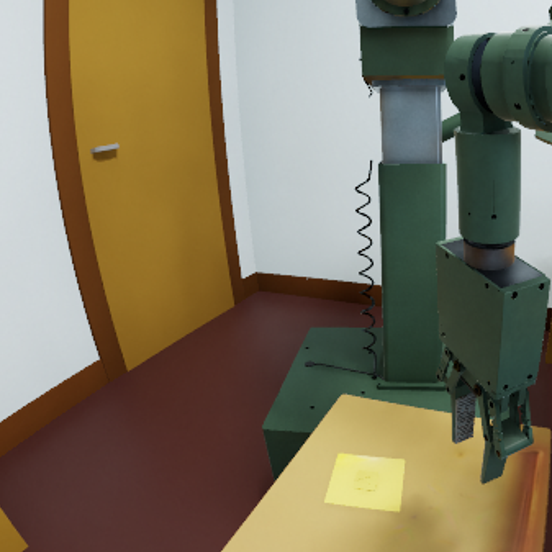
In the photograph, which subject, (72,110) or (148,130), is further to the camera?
(148,130)

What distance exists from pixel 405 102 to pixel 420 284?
40.0 cm

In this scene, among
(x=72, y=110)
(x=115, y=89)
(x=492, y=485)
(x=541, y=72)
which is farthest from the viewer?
(x=115, y=89)

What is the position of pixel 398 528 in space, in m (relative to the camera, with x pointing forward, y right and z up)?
(0.440, 0.140, -0.303)

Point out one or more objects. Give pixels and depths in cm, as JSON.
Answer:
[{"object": "yellow paper square", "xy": [339, 495], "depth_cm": 50.9}]

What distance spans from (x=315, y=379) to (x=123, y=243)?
1.195 meters

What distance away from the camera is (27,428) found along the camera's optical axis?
4.961 ft

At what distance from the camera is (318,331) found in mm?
1381

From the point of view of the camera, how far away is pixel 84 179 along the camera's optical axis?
168.5 centimetres

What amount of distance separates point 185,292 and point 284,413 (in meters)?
1.368

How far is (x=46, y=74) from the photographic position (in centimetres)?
145.8

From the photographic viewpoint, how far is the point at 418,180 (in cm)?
85.2

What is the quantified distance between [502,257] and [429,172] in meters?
0.637

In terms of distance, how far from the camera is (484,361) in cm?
28.1

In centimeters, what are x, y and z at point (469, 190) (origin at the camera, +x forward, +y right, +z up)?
(24.7, 11.8, 5.6)

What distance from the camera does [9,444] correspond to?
1436 millimetres

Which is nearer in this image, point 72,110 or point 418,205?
point 418,205

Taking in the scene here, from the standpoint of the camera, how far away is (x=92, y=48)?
159.2 centimetres
